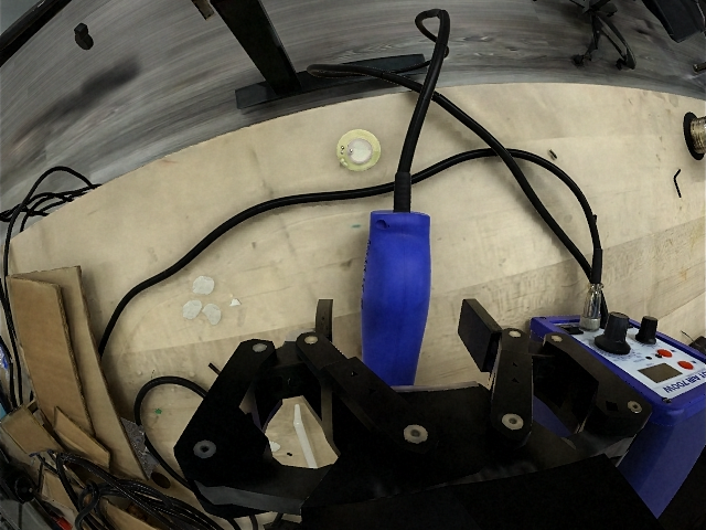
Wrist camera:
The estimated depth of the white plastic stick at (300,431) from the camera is 22.0 centimetres.
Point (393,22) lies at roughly 98.8 centimetres from the camera.
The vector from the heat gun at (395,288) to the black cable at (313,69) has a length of 21.2 centimetres.
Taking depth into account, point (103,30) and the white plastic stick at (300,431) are 189.2 centimetres apart.
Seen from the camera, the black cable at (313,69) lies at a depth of 24.3 centimetres.
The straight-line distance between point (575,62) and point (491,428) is 164.6 centimetres.
